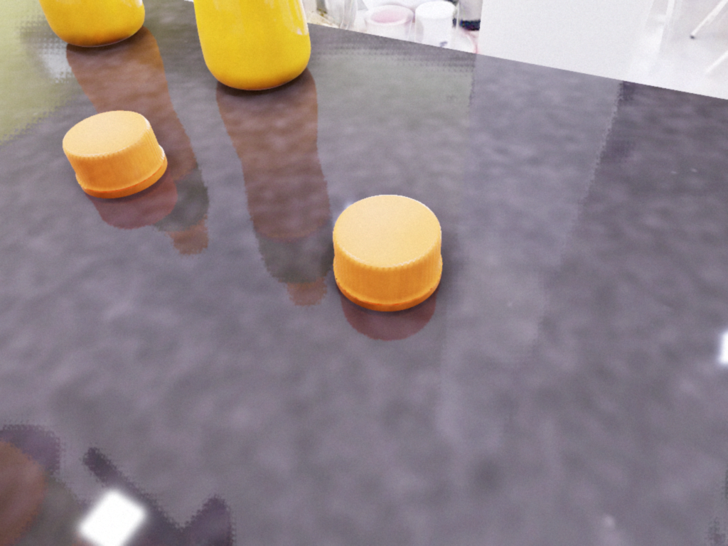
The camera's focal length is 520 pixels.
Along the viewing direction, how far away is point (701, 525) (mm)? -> About 105 mm.
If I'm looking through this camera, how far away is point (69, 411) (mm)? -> About 129 mm.
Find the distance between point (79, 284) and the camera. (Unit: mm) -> About 158 mm.
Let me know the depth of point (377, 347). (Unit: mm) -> About 137 mm.
